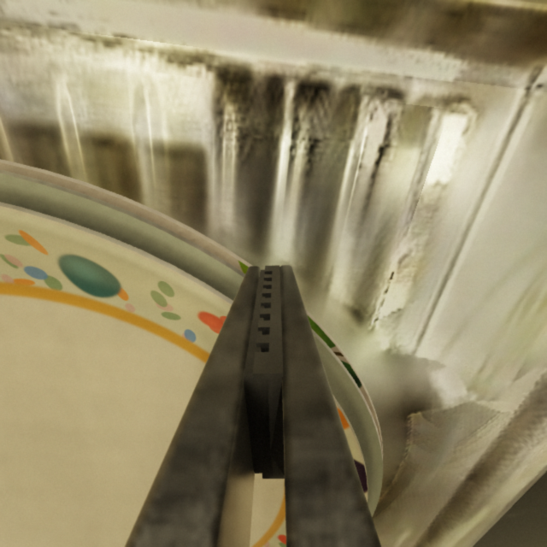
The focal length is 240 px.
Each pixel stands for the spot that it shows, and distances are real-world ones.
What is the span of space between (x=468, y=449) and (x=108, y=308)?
0.664ft

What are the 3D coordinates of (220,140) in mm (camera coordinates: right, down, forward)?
(-17, -43, 77)

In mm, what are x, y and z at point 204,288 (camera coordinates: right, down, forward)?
(-20, 4, 68)

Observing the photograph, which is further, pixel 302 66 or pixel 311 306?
pixel 311 306

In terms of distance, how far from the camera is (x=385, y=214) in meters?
0.085

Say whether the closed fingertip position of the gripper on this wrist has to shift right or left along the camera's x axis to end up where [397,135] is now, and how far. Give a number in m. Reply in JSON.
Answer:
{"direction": "right", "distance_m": 0.040}

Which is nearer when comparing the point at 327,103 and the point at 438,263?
the point at 327,103

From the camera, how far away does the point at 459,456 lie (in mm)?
143

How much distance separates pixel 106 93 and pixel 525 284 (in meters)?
0.164

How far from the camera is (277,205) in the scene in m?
0.084

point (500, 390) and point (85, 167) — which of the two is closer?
point (85, 167)

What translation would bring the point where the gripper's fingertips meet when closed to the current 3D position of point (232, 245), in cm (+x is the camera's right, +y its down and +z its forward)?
(-1.5, -1.9, 1.9)

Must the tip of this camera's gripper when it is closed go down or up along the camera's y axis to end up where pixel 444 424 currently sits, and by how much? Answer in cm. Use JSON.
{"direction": "down", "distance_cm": 7.4}

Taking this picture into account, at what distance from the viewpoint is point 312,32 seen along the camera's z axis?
65 millimetres

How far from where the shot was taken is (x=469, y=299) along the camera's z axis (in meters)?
0.100

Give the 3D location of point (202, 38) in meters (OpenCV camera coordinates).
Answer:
(-0.020, -0.065, 0.067)

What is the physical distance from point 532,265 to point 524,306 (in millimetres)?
19

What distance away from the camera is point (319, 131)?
0.247 ft

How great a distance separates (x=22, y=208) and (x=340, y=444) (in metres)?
0.085

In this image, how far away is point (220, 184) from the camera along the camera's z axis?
0.083m

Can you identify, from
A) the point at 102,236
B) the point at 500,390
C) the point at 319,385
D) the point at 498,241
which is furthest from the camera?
the point at 500,390

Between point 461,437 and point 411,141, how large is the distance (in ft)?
0.523

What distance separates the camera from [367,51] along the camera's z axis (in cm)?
6.7

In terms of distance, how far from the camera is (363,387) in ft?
0.298

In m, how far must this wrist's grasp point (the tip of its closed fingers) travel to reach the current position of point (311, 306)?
0.034

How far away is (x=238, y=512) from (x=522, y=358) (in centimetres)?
14.8

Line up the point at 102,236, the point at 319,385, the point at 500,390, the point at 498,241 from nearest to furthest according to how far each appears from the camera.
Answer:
1. the point at 319,385
2. the point at 102,236
3. the point at 498,241
4. the point at 500,390
